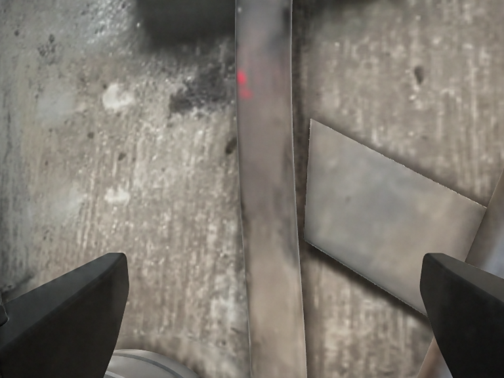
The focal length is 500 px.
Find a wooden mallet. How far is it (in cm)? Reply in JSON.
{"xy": [271, 276], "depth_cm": 30.2}
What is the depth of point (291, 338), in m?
0.296
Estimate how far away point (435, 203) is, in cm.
29.2
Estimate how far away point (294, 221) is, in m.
0.303
